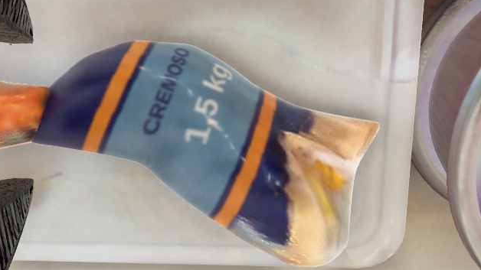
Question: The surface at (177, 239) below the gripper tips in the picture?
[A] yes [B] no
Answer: [A]

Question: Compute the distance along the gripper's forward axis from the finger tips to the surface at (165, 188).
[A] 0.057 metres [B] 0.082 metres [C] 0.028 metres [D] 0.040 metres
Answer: [A]

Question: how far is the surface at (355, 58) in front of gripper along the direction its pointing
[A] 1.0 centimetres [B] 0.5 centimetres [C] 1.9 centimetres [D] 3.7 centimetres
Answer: [D]

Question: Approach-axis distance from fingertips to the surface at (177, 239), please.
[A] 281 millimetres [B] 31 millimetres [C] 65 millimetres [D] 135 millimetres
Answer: [C]

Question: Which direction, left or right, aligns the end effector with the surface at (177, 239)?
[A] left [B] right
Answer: [B]

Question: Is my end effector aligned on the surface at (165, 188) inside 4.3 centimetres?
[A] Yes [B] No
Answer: [B]

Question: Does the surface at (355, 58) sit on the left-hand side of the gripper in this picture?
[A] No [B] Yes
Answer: [A]

